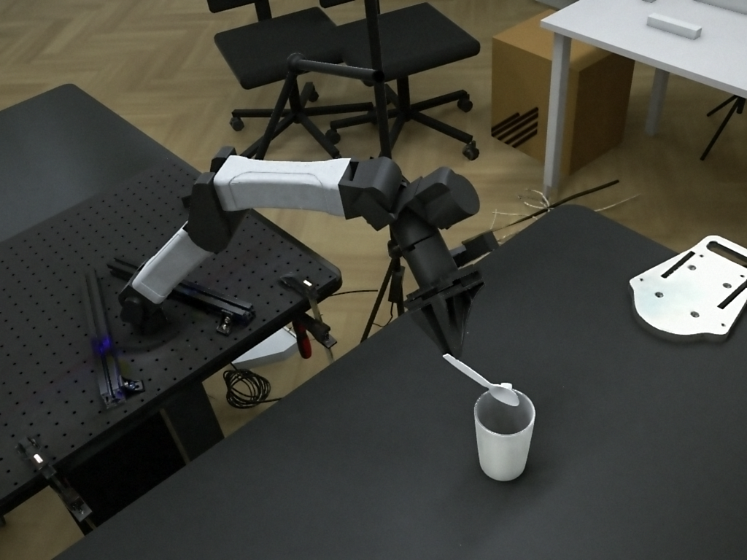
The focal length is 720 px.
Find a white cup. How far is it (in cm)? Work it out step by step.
Pixel: (498, 451)
Edges: (504, 382), (504, 481)
Size in the image = 481 - 382 = 99 px
Physical size: about 14.5 cm
Distance = focal length * physical size / size in the image = 720 * 14.5 / 99 = 105.5 cm
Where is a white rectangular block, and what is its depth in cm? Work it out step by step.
Pixel: (694, 30)
Edges: (647, 18), (701, 34)
Size in the image = sqrt((701 - 647)^2 + (34 - 18)^2) = 56 px
Physical size: about 16.3 cm
Distance = focal length * physical size / size in the image = 720 * 16.3 / 56 = 209.6 cm
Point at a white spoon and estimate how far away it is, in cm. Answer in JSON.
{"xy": [506, 394], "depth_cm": 97.5}
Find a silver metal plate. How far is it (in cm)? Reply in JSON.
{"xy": [718, 278], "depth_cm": 131.6}
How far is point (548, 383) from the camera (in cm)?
120.6
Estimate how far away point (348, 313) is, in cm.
243.1
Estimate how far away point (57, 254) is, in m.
1.462
